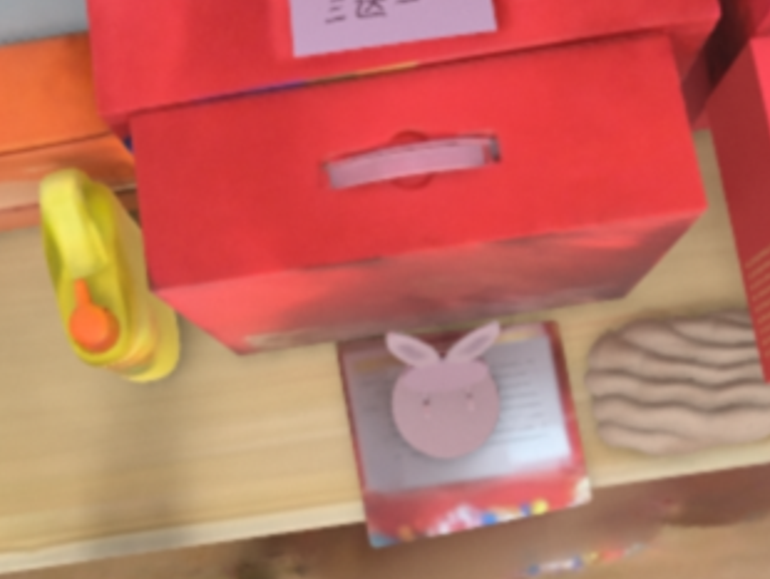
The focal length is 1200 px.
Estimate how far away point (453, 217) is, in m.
0.760
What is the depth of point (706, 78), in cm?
102.7
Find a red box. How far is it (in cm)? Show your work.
Pixel: (450, 182)
Opposite edges: (144, 242), (697, 157)
Apparent size = √((697 − 144)² + (242 − 157)²) = 559 px
Physical size ≈ 35.4 cm
Depth = focal length × physical size / apparent size = 1200 × 35.4 / 559 = 76.0 cm
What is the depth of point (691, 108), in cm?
109.1
